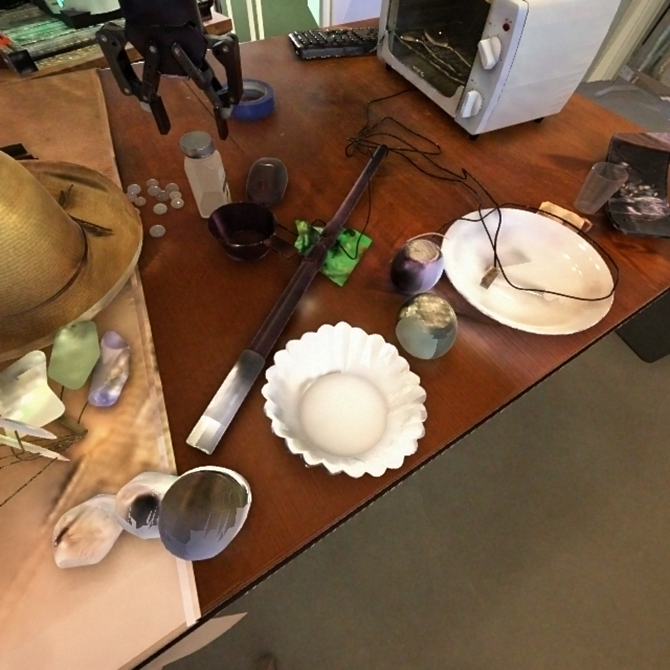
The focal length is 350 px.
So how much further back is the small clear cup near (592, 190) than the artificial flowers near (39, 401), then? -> 199 millimeters.
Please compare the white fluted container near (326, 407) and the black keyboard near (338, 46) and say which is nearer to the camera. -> The white fluted container.
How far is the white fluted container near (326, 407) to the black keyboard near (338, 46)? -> 887 millimeters.
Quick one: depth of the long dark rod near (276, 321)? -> 405 millimeters.
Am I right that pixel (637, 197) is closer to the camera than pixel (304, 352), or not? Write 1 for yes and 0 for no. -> 0
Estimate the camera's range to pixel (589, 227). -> 538 millimeters.
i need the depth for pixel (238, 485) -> 293 millimeters.
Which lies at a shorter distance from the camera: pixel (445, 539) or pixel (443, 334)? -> Pixel (443, 334).
